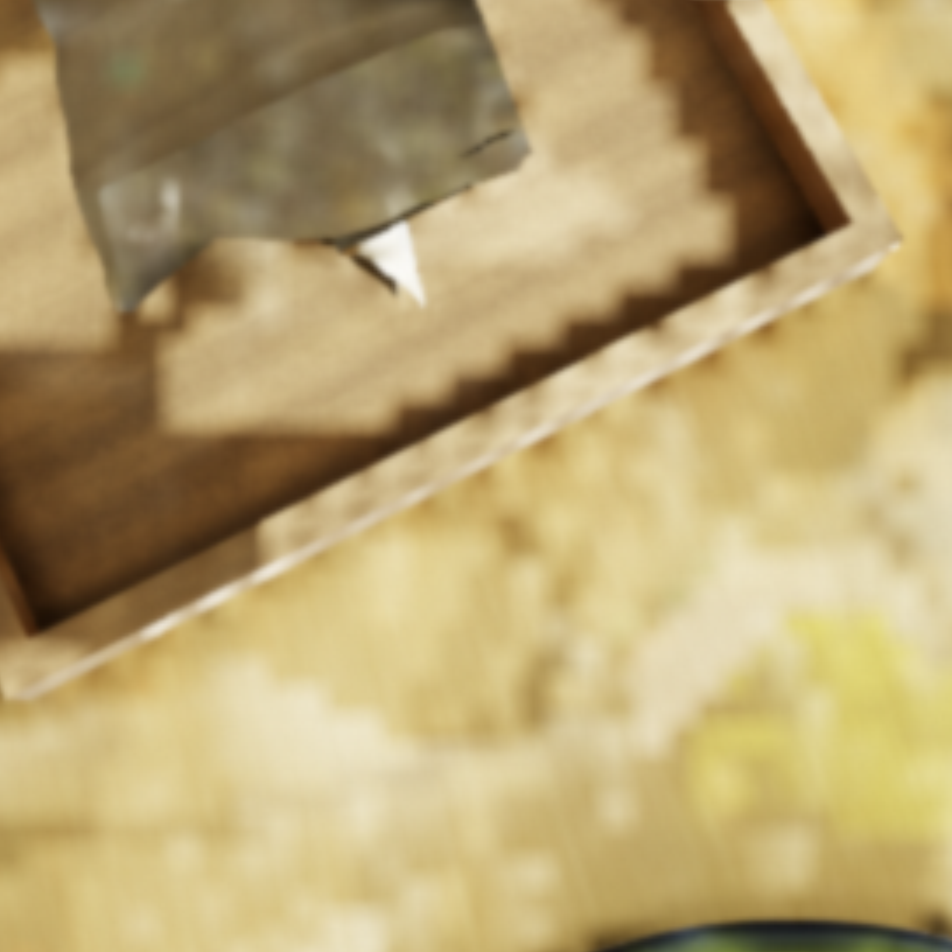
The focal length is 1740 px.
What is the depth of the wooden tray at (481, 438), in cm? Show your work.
Real size ≈ 19.9 cm
Edge pixels: (0, 685), (895, 227)
Size in the image = √((895 − 0)² + (685 − 227)²) = 1005 px
Depth = focal length × real size / size in the image = 1740 × 19.9 / 1005 = 34.5 cm
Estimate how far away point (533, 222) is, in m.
0.38
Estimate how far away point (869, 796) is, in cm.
35.7
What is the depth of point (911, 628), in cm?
36.6
